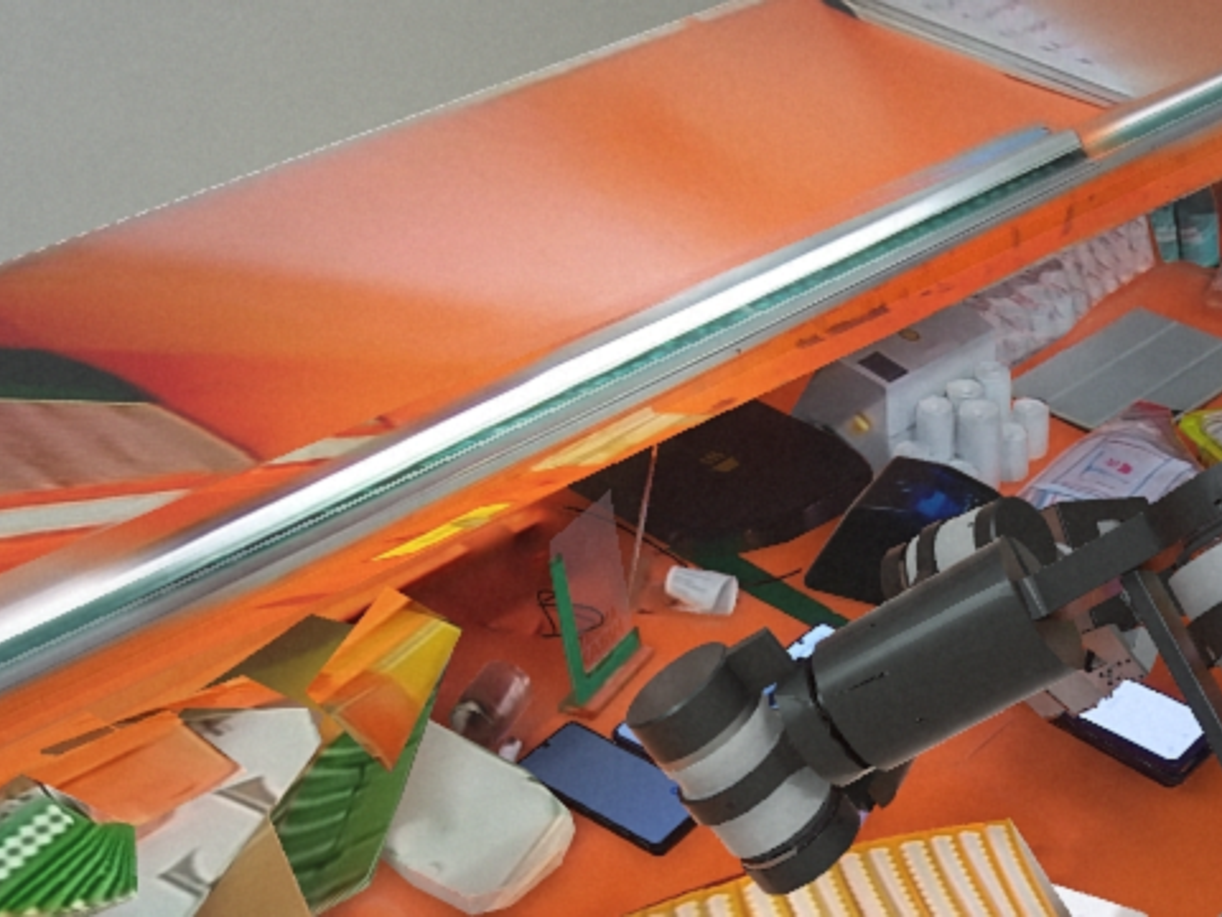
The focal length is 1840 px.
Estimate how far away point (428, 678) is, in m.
1.41
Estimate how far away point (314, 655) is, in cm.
146.2
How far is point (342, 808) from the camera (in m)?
1.42
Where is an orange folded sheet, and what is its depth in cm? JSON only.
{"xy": [383, 663], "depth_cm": 143.4}
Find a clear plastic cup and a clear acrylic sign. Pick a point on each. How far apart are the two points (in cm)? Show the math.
Clear plastic cup: pixel (490, 689), depth ≈ 160.5 cm
Clear acrylic sign: pixel (602, 653), depth ≈ 166.8 cm
Offset across the image ≈ 10.1 cm
Depth offset = 166.8 - 160.5 = 6.3 cm
Distance = sqrt(offset across the image^2 + depth offset^2) = sqrt(10.1^2 + 6.3^2) = 11.9 cm
